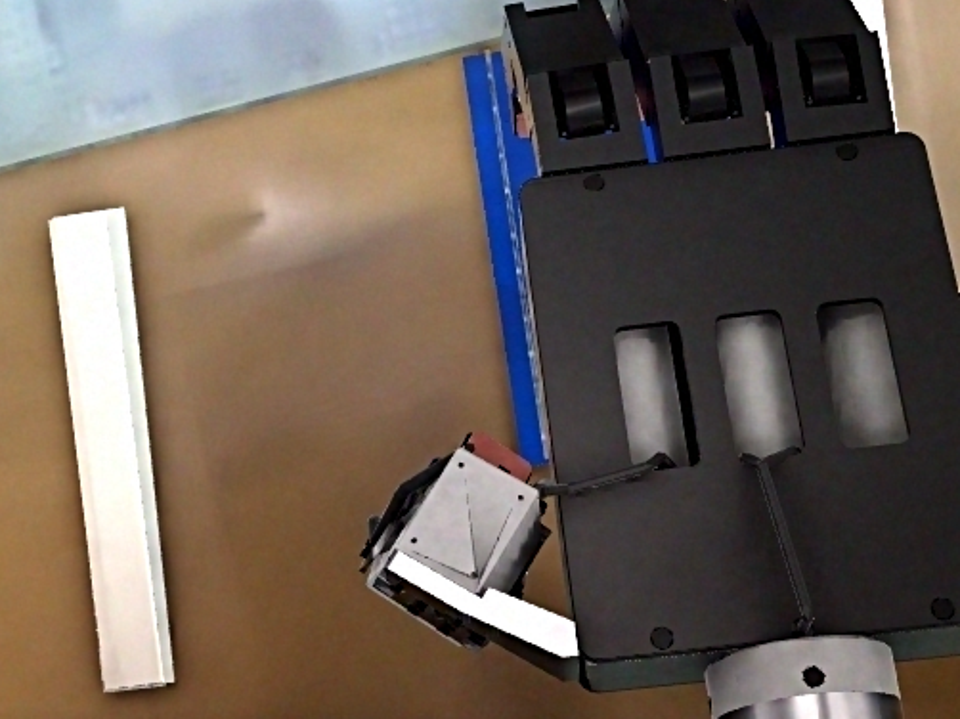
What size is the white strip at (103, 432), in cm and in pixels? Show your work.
Real size: about 17.9 cm
Edge pixels: (78, 216), (134, 686)
Size in pixels = sqrt((134 - 78)^2 + (686 - 216)^2) = 473 px
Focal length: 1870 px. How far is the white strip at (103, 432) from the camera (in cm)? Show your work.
Depth = focal length * real size / size in pixels = 1870 * 17.9 / 473 = 70.8 cm
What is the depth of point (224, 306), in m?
0.71
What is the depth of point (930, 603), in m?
0.44
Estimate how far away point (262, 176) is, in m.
0.72
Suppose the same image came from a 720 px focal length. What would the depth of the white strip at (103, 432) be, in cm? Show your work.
Depth = focal length * real size / size in pixels = 720 * 17.9 / 473 = 27.2 cm
